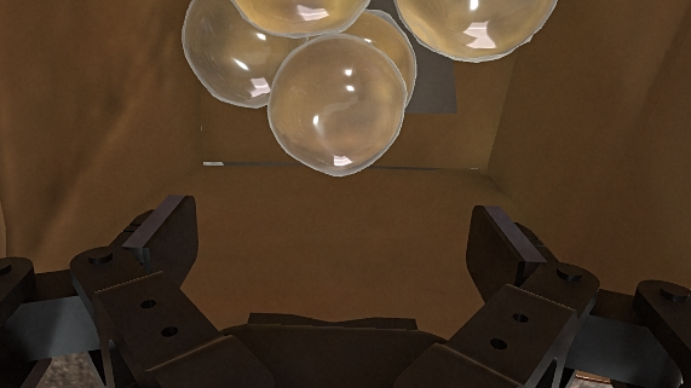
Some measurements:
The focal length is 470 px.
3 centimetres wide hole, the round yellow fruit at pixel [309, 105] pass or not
No

